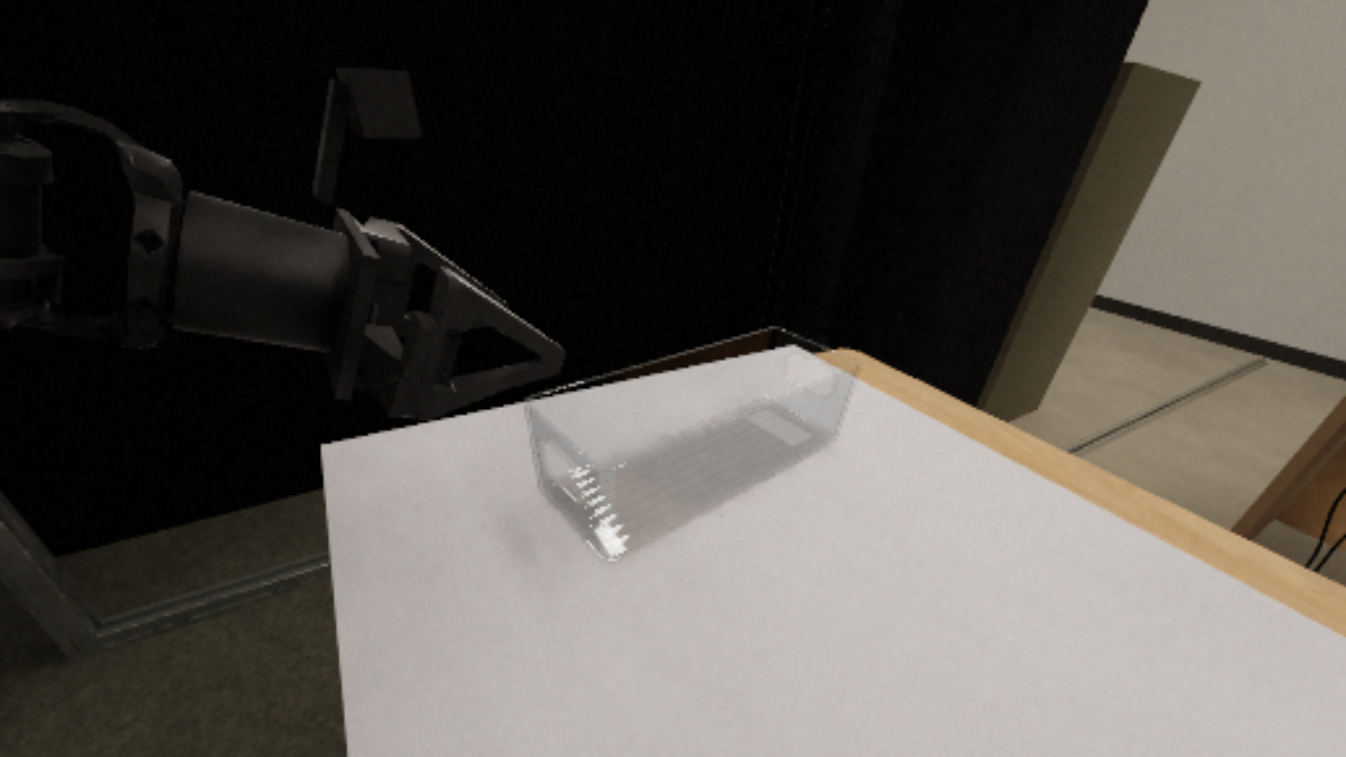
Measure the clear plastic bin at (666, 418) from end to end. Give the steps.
Real size ≈ 25.2 cm
Edges: (539, 488), (850, 399)
Apparent size = √((850 - 539)² + (488 - 399)²) = 323 px
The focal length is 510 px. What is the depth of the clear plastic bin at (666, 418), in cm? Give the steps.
Distance = focal length × real size / apparent size = 510 × 25.2 / 323 = 39.8 cm
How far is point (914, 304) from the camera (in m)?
1.510
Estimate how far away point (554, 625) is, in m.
0.271
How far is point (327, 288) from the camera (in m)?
0.222
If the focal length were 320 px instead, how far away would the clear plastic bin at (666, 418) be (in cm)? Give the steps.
Distance = focal length × real size / apparent size = 320 × 25.2 / 323 = 25.0 cm
